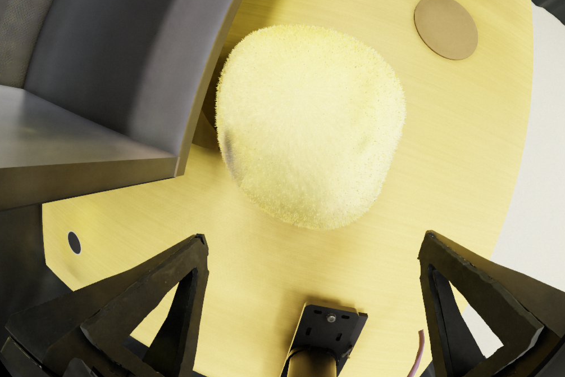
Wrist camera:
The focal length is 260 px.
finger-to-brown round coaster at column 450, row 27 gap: 34 cm
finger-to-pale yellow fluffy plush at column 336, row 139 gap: 10 cm
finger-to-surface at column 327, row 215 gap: 11 cm
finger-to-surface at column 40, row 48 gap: 40 cm
